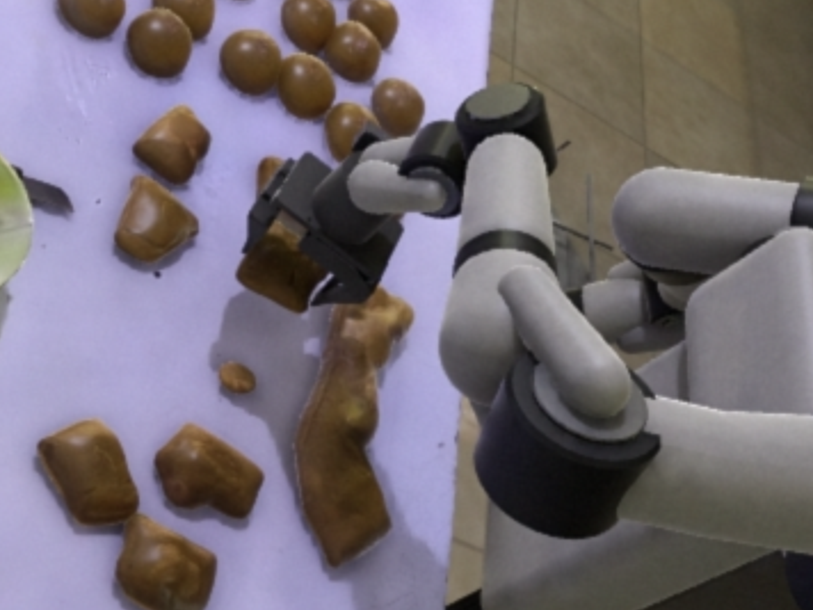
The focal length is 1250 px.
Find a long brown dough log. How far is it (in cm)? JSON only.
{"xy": [336, 478], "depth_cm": 98.7}
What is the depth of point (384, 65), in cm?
134.1
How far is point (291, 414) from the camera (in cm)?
103.4
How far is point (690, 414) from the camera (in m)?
0.65
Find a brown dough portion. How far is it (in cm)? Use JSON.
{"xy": [229, 480], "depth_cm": 93.7}
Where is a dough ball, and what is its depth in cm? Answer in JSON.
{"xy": [302, 21], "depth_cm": 125.3}
